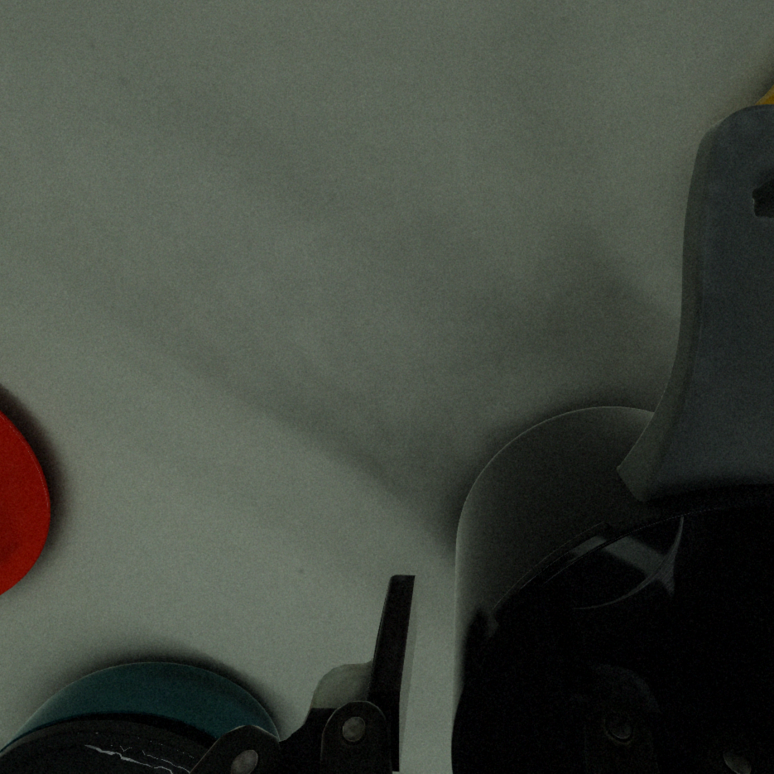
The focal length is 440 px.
Relative to the fingertips, the closer of the spot at (286, 132) and the spot at (429, 430) is the spot at (429, 430).
As shown by the wrist cam, the gripper reaches the spot at (433, 466) in aim by moving up.
Looking down the gripper's axis, the fingertips are behind the spot at (433, 466) by 4.7 centimetres.
Measured left/right from the fingertips, the spot at (433, 466) sits 1.4 centimetres left.
